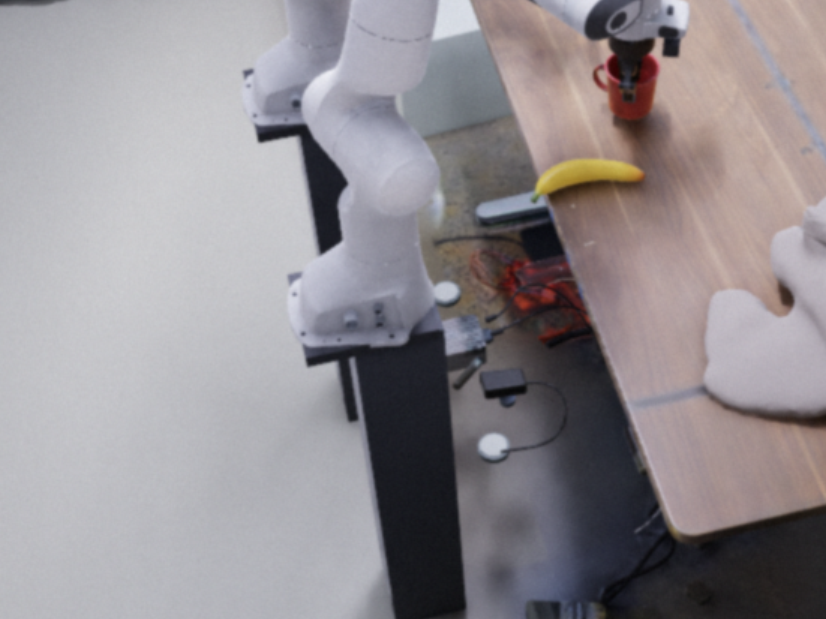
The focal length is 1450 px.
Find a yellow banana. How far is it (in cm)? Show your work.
Pixel: (576, 173)
Edge pixels: (536, 185), (630, 164)
Size in pixels = sqrt((630 - 536)**2 + (185 - 164)**2) = 96 px
Real size ~ 16.0 cm
Depth = focal length * real size / size in pixels = 1450 * 16.0 / 96 = 241.7 cm
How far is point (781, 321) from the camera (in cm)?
212.7
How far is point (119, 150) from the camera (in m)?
3.75
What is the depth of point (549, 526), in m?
2.96
